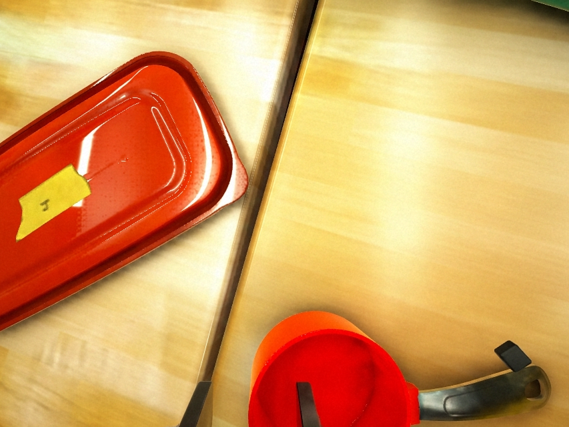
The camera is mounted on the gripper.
Distance from the point at (282, 344) to the red lid at (123, 191)? (in centimetres) Number only. 13.2
How much distance separates the camera from the point at (282, 344)? (in centimetres) Number only. 12.6
Find the distance between the red lid at (123, 191) and the camera. (in centimetres) Number only. 17.2
depth from camera for the point at (123, 322)
(in centimetres) Number only. 18.4
Please tell me the depth of the point at (389, 326) as seen from the camera. (in centimetres) Number only. 16.3
